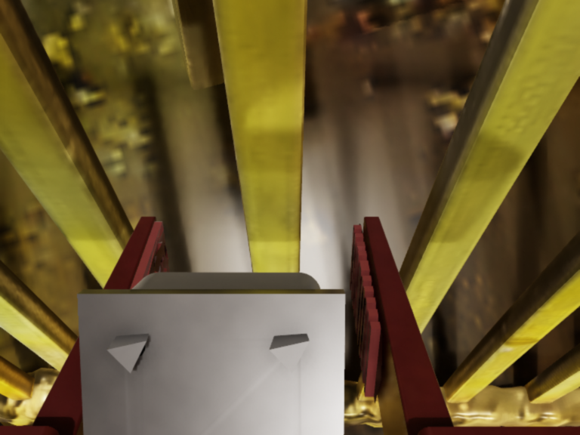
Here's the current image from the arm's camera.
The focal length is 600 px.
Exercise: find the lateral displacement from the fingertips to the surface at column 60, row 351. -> Compared with the fingertips, the surface at column 60, row 351 sits off to the side by 106 millimetres to the left.
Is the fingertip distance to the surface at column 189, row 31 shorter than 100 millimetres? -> nope
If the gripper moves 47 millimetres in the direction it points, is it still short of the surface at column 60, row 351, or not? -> yep
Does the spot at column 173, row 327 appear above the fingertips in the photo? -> Nope.
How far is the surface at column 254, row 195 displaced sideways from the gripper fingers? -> With respect to the gripper tips, the lateral displacement of the surface at column 254, row 195 is 2 millimetres to the left.
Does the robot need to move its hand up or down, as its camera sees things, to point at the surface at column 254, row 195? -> To aim directly at the surface at column 254, row 195, the end effector must shift, in its own camera frame, up.
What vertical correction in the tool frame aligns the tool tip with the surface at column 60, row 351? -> In the eye-in-hand camera, the up/down gap between the gripper's aim and the surface at column 60, row 351 is 120 millimetres down.
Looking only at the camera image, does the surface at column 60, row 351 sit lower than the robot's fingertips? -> Yep.
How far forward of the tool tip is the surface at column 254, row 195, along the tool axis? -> The forward distance from the fingertips along the gripper's pointing direction to the surface at column 254, row 195 is 9 millimetres.
